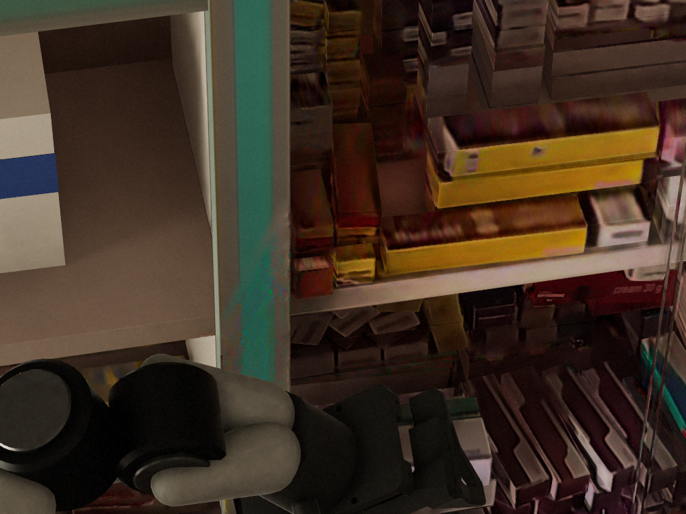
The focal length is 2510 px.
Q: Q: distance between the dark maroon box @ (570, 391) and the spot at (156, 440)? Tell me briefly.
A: Just about 0.66 metres.
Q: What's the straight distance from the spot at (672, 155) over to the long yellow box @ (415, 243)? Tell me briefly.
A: Around 0.18 metres, point to point.
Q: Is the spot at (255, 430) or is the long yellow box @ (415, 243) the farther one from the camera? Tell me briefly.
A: The long yellow box @ (415, 243) is the more distant one.
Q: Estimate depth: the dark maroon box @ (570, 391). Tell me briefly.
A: It's 1.88 metres away.
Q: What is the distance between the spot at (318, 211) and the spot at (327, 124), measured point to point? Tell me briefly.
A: Best guess: 0.06 metres.
